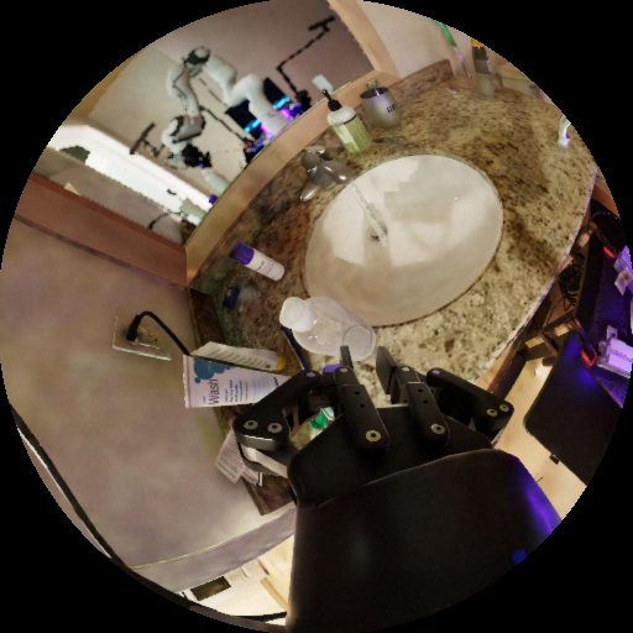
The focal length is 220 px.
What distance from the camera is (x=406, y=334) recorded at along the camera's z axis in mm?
284

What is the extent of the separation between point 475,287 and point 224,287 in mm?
563

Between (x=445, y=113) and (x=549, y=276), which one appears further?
(x=445, y=113)

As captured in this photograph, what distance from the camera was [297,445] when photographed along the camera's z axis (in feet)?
1.06

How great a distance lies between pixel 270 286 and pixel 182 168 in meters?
0.33

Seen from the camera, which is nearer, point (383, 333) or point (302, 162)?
point (383, 333)

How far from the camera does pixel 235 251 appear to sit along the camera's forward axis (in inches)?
13.75

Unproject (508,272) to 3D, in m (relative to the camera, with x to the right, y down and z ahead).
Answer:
(0.266, -0.061, 0.218)

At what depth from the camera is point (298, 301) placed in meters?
0.19

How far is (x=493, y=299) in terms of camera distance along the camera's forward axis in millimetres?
226

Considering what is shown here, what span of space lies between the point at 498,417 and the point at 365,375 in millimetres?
235

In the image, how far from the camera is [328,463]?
62mm

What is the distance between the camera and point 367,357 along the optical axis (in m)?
0.30

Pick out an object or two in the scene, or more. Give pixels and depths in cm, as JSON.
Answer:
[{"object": "faucet handle", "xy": [309, 155], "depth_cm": 36.8}, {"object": "small white bottle", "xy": [262, 262], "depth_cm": 39.3}, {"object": "silver faucet", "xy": [333, 173], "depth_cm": 34.5}, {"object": "clear bottle", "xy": [329, 331], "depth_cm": 20.1}, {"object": "tall white tube", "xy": [204, 382], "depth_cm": 22.2}, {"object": "silver metal cup", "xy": [380, 113], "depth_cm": 35.0}]

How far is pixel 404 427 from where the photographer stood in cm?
7.7

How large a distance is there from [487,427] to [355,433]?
0.07 metres

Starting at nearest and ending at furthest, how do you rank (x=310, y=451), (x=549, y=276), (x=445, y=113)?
(x=310, y=451) < (x=549, y=276) < (x=445, y=113)

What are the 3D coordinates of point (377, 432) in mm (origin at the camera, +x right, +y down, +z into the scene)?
(22, 41, 69)
